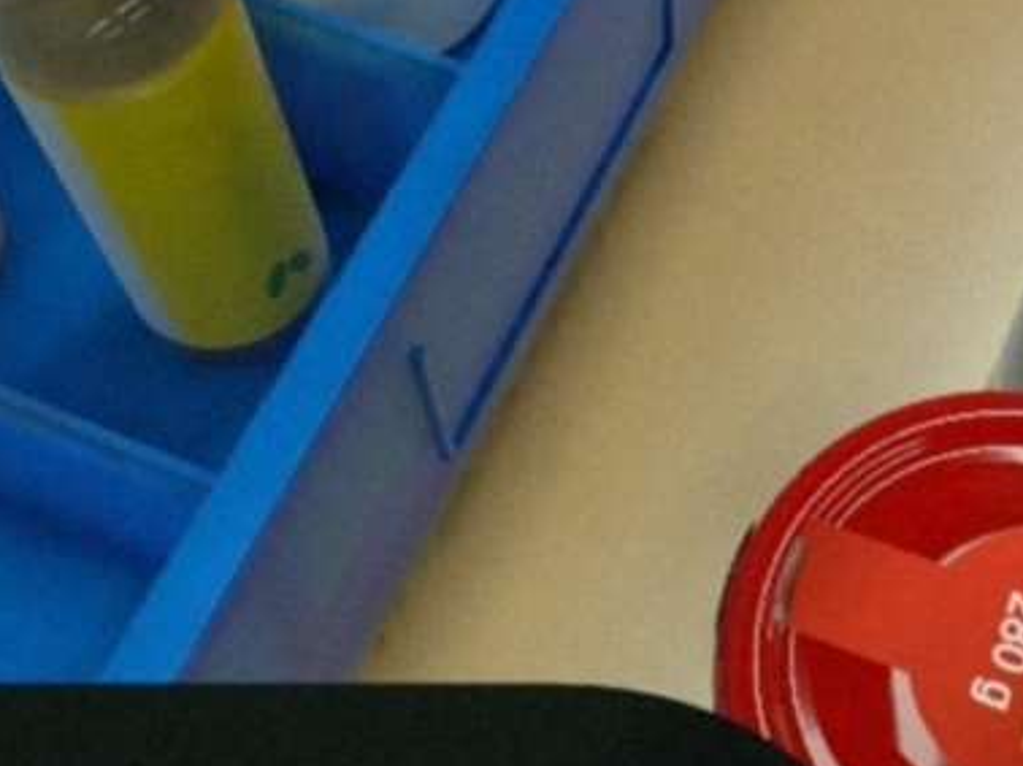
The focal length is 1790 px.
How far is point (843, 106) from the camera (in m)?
0.39
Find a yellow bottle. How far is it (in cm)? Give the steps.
Pixel: (185, 71)
Edge pixels: (51, 159), (270, 81)
Span in the image = √((270 − 51)² + (159 − 81)²) = 232 px
True span ≈ 3.6 cm
Distance = focal length × true span ÷ span in the image = 1790 × 3.6 ÷ 232 = 27.8 cm
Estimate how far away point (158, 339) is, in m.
0.35
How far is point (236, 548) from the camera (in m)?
0.25
